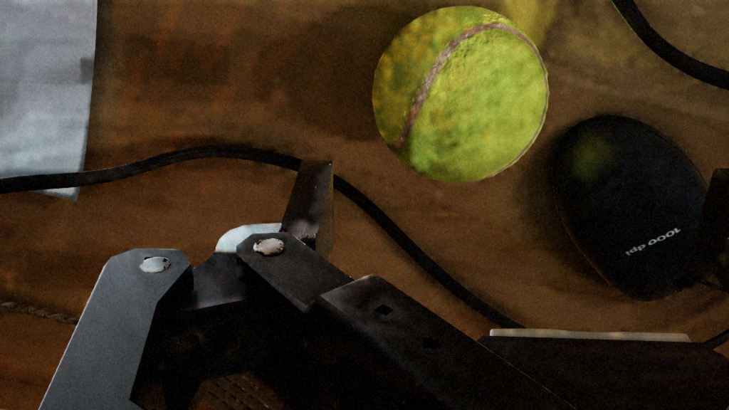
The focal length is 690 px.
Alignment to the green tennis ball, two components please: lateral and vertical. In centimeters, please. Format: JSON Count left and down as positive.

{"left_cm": 0.4, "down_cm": -1.2}

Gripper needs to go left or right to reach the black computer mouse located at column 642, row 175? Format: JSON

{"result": "right"}

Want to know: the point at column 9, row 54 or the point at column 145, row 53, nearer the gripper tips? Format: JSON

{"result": "point at column 145, row 53"}

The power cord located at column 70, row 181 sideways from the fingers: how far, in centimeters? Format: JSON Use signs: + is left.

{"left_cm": 16.0}

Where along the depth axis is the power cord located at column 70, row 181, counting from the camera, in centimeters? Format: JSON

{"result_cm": 28.8}

